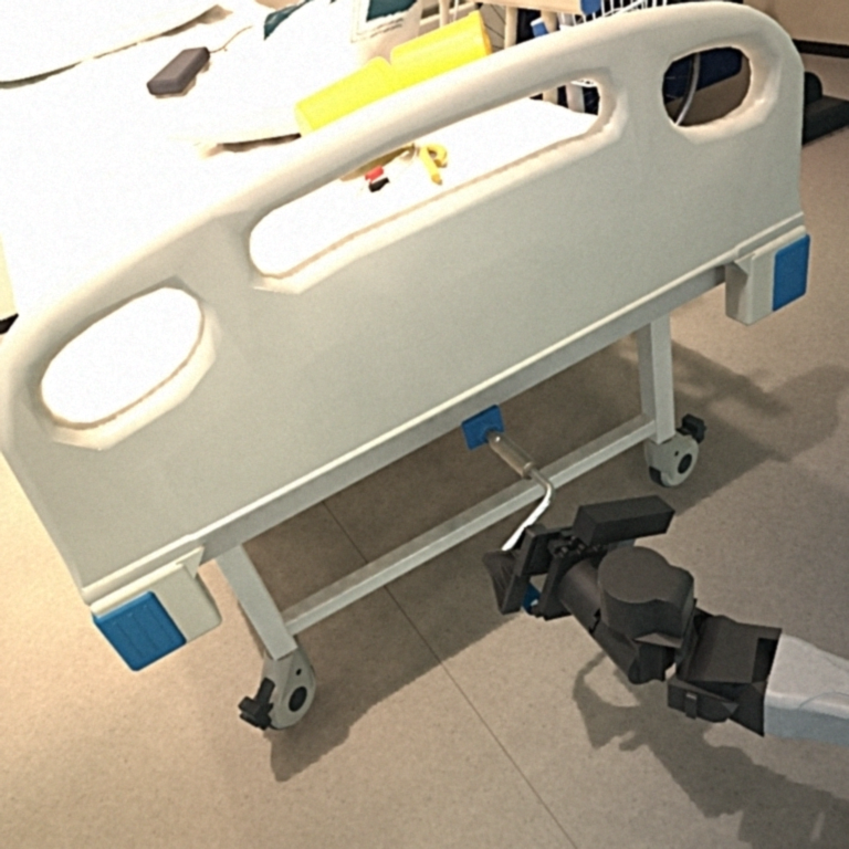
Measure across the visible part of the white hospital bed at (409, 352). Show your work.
Physical span ≈ 95.2 cm
Endpoints: (74, 582), (803, 84)
Apparent span = √((803 - 74)² + (582 - 84)²) = 883 px
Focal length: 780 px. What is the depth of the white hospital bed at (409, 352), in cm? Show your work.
Depth = focal length · physical span / apparent span = 780 · 95.2 / 883 = 84.1 cm
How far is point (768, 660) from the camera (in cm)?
63.5
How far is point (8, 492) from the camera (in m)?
1.872
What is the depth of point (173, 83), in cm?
175.2
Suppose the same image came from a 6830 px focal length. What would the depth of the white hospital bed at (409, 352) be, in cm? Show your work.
Depth = focal length · physical span / apparent span = 6830 · 95.2 / 883 = 736.4 cm
